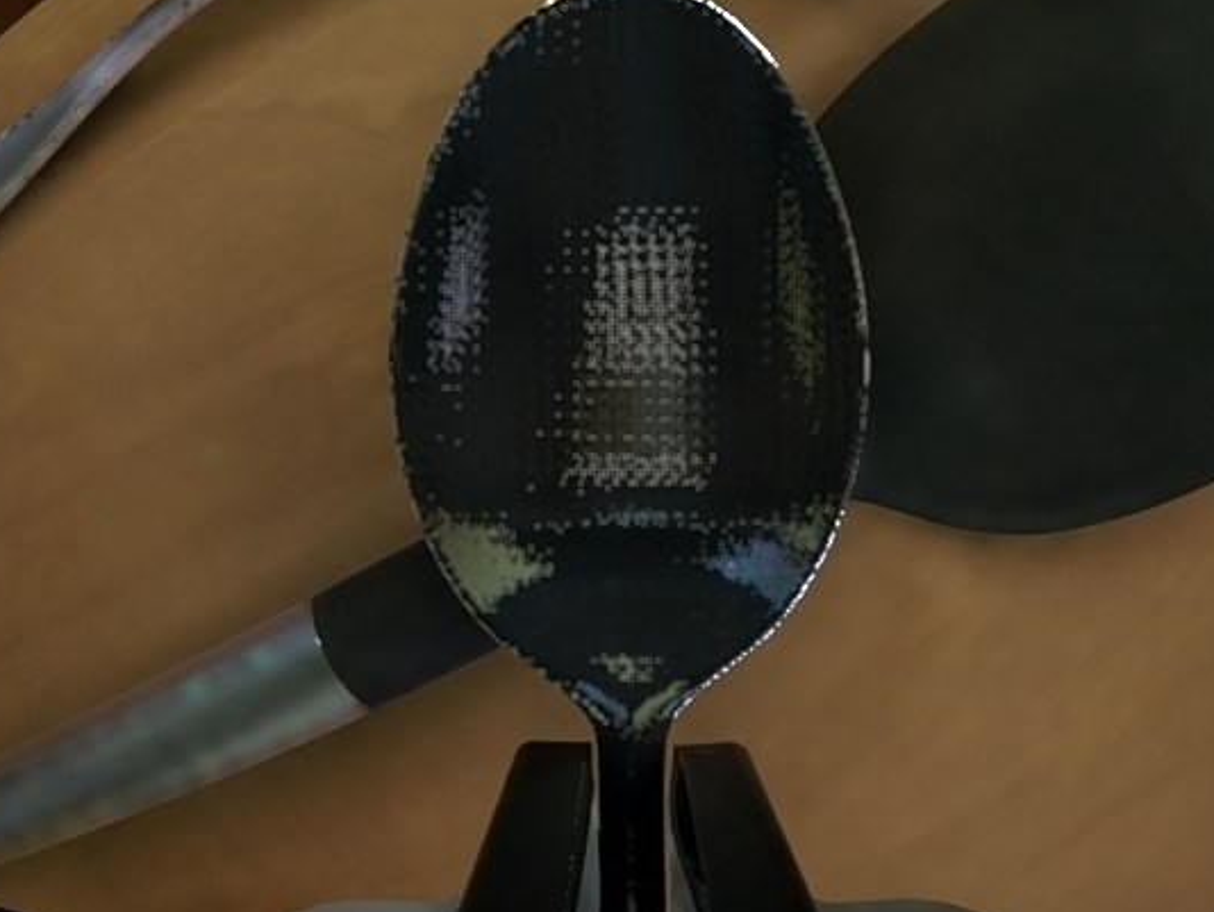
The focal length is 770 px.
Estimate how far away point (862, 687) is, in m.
0.12
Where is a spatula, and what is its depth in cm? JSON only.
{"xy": [1137, 328], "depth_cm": 9.8}
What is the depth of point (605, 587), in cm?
6.9
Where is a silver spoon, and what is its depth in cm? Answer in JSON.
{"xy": [601, 349], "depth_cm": 6.9}
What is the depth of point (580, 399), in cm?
7.0
